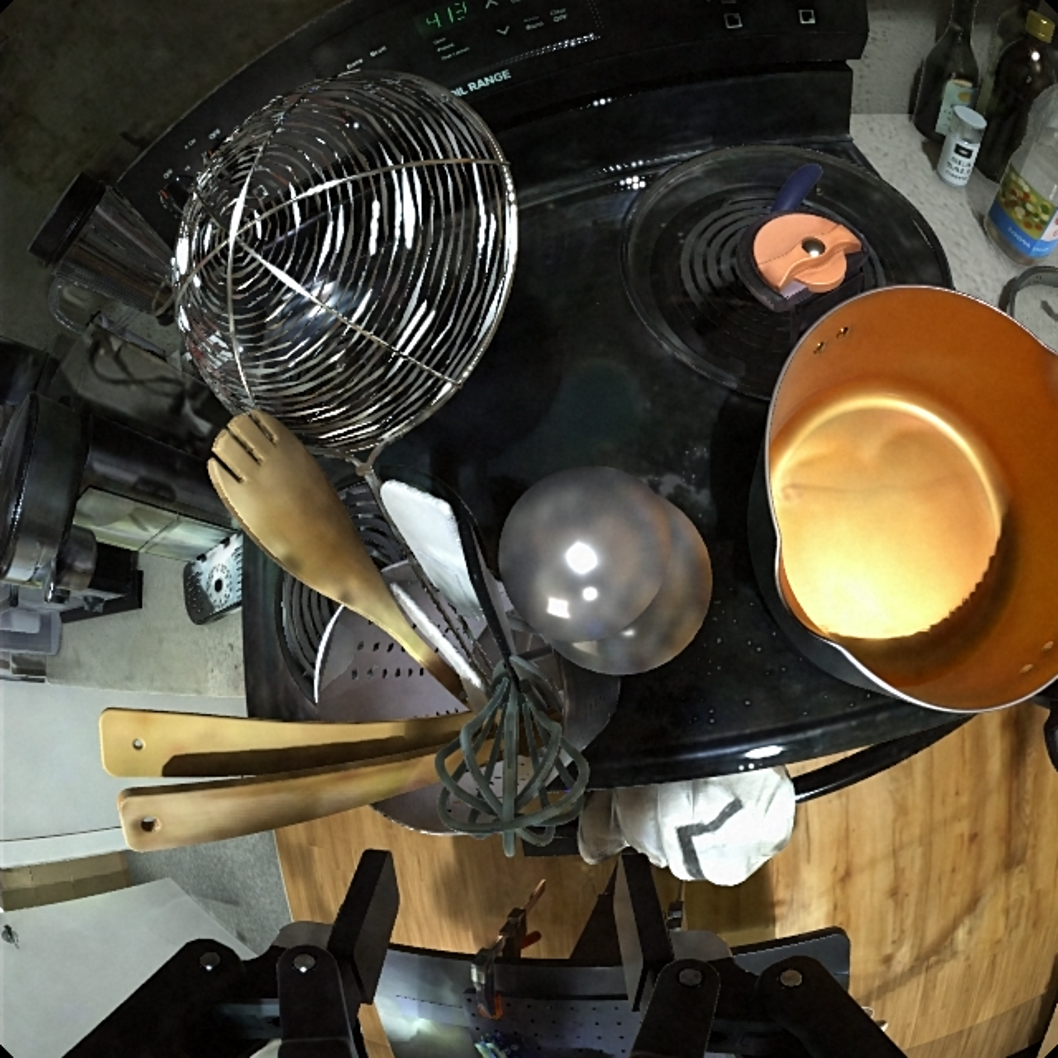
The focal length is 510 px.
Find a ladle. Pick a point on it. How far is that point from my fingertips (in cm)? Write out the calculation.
Where the fingertips would meet: at (505, 872), depth ≈ 11.3 cm
Ladle: at (567, 538), depth ≈ 14.6 cm
Forward = object depth − fingertip depth = 14.6 − 11.3 = 3.3 cm
Right of the fingertips ≈ 1.7 cm
Down from the fingertips ≈ -8.8 cm
Total distance = √(forward² + right² + down²) = √(3.3² + 1.7² + (-8.8)²) = 9.6 cm
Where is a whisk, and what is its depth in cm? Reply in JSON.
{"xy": [511, 822], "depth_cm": 13.6}
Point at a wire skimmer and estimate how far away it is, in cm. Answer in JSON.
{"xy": [432, 407], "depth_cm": 17.0}
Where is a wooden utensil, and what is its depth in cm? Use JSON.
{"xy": [275, 500], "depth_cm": 15.8}
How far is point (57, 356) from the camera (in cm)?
43.4
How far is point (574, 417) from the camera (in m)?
0.408
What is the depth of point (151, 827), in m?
0.122
